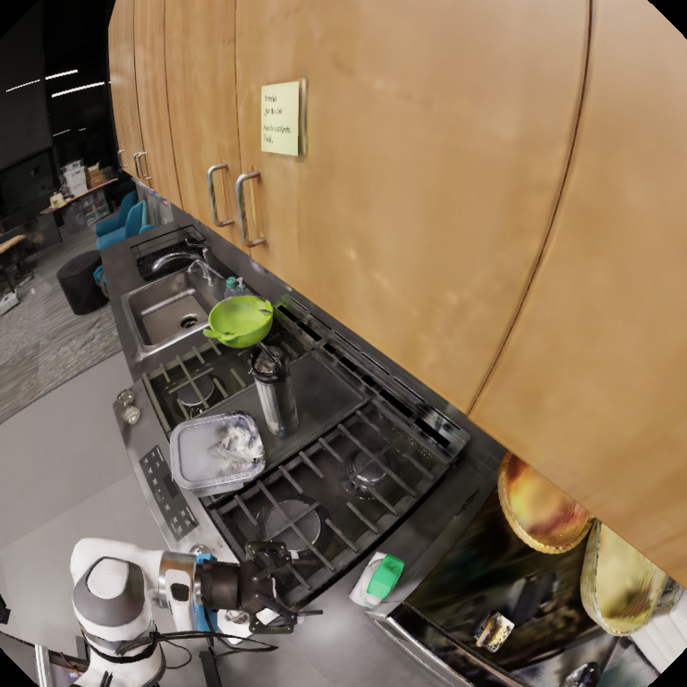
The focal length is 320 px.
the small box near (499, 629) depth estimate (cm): 23.7
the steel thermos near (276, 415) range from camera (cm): 64.2
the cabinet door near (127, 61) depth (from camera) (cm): 65.5
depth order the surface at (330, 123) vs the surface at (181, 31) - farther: surface at (181, 31)
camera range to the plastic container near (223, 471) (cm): 56.6
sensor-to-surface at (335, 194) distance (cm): 27.5
